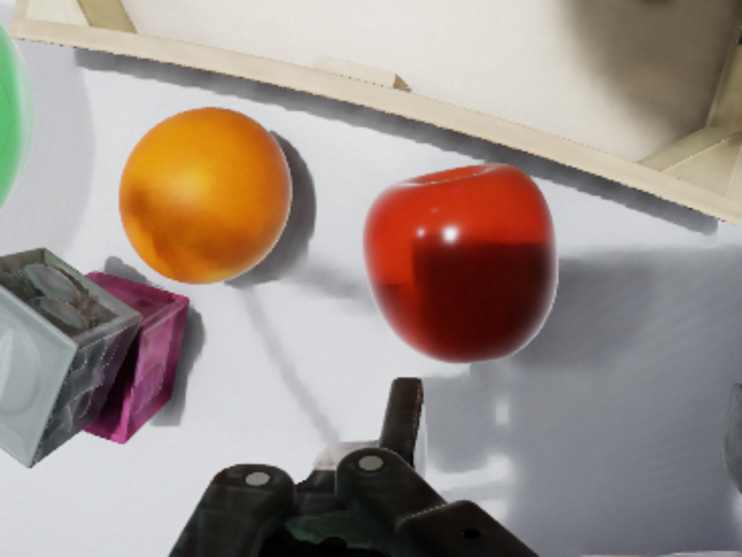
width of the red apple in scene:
7.1 centimeters
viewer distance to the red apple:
23.3 centimeters
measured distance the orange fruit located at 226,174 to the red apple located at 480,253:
9.4 centimeters
